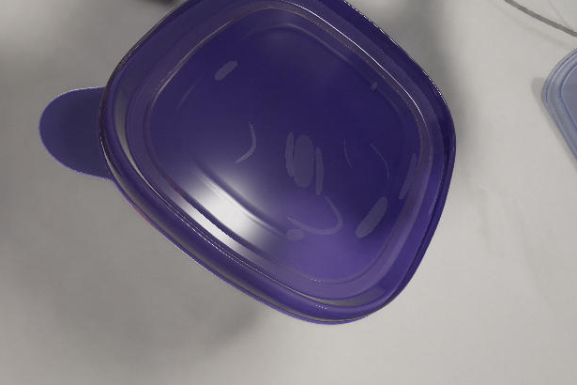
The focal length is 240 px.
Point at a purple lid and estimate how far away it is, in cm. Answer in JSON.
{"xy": [265, 156], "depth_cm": 11.5}
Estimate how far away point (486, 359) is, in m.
0.12
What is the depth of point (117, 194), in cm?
9.6
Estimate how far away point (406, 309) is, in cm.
11.8
